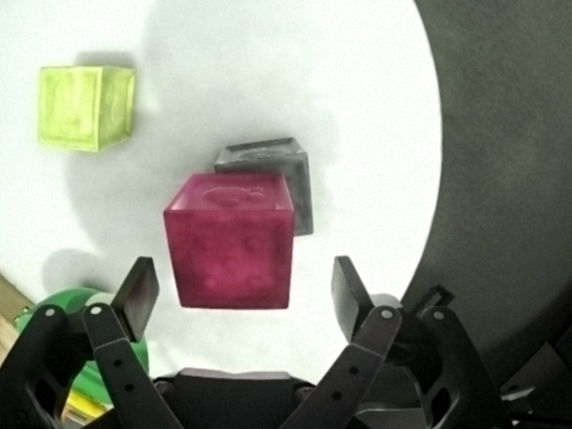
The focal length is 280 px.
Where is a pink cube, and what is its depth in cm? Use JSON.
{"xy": [209, 254], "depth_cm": 11.8}
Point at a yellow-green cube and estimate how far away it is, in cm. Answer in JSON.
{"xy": [74, 97], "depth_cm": 14.1}
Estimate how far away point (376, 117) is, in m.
0.200
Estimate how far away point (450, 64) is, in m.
0.836
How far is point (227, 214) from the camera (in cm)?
10.8
